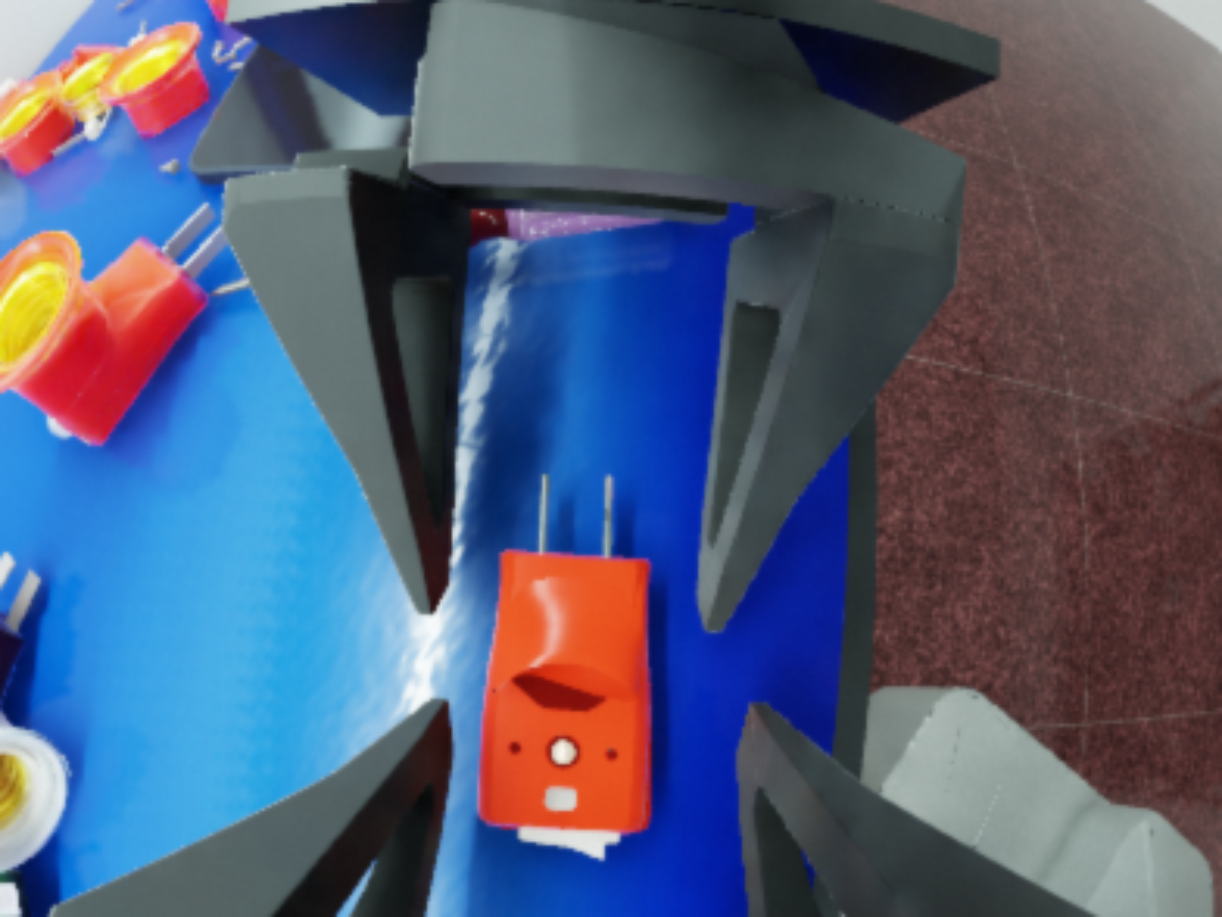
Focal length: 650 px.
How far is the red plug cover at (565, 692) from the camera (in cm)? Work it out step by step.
Real size: about 2.9 cm
Opposite edges: (486, 687), (648, 698)
Size in pixels = sqrt((648 - 486)^2 + (698 - 687)^2) = 162 px
Depth = focal length * real size / size in pixels = 650 * 2.9 / 162 = 11.6 cm
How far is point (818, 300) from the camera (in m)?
0.075
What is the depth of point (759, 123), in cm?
6.8
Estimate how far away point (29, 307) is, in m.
0.113
